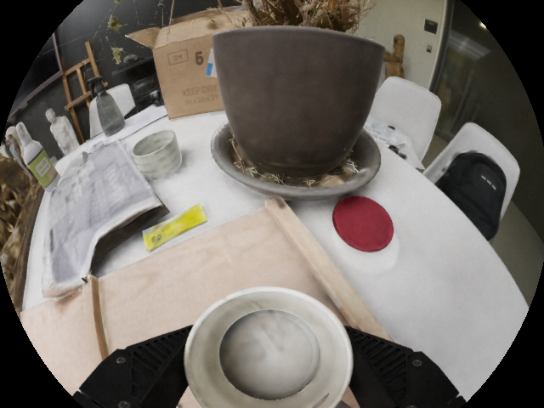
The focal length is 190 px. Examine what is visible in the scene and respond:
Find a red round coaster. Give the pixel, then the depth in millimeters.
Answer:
(359, 220), 228 millimeters

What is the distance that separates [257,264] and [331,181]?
0.162 m

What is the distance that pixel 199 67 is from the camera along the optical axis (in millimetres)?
361

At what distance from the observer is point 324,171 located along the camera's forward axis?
263mm

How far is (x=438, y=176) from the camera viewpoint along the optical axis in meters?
0.669

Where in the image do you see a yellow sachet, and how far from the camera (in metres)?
(166, 229), 0.215 metres

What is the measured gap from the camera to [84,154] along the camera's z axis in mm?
347

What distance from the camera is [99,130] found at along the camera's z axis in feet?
3.116

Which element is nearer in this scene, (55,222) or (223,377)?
(223,377)

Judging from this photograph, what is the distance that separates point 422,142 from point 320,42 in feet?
3.385

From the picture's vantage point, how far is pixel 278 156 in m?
0.229

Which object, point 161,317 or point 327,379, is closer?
point 327,379

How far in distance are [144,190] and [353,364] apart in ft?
0.969

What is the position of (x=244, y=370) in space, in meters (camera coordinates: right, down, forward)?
(-0.022, 0.134, 0.112)

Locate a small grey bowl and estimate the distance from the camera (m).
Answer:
(149, 156), 0.245 m

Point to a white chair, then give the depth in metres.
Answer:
(406, 115), 0.832 metres

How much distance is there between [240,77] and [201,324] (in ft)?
0.667

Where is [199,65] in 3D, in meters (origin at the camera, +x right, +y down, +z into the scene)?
(-0.176, -0.337, 0.356)

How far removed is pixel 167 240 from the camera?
20.9cm

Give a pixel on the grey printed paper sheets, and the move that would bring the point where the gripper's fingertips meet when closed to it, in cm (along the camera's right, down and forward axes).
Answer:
(104,187), offset (-29.8, -11.5, 14.7)

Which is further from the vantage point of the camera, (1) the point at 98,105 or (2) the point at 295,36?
(1) the point at 98,105

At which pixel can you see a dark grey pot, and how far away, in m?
[281, 85], 0.151 m

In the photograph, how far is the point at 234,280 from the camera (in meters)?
0.180
